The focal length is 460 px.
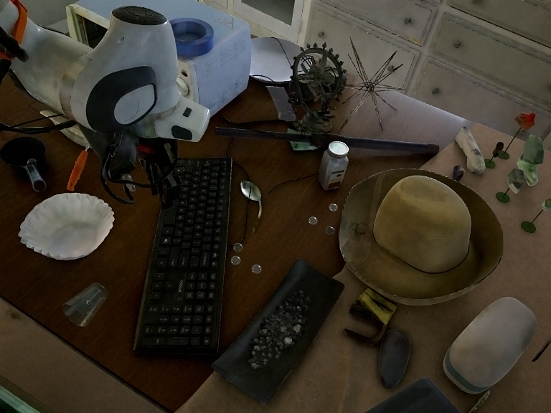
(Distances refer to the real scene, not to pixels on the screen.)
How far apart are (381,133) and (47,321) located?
85.6 centimetres

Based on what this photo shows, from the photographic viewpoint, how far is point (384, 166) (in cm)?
109.6

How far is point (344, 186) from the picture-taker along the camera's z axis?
1.04 meters

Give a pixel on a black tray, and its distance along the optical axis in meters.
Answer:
[272,353], 0.753 meters

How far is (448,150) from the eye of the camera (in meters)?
1.16

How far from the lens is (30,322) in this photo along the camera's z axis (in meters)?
1.54

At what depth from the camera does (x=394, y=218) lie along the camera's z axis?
84.3 cm

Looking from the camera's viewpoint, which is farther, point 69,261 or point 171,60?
point 69,261

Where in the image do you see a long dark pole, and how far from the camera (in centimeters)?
[353, 143], 108.7 centimeters

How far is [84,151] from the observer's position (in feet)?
3.17

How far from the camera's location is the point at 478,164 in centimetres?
109.2

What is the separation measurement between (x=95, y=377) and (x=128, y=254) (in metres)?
0.79

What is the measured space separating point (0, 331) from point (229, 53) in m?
1.19

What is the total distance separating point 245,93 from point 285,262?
1.763 ft

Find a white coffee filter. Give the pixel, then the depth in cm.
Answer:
[67, 226], 88.6 cm

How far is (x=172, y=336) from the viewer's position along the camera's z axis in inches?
29.68

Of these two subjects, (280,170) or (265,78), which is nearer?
(280,170)

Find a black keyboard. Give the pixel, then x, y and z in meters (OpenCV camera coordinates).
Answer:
[163,325], at (-0.185, 0.198, 0.766)

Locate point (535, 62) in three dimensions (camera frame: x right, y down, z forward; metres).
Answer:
(1.100, -0.609, 1.951)

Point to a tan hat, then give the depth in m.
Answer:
[422,245], 0.816 m

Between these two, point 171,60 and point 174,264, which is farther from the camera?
point 174,264

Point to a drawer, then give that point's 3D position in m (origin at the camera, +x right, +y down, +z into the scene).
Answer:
[459,39], at (0.833, -0.759, 2.089)

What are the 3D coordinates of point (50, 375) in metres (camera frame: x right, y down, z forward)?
(-0.701, 0.526, 1.437)
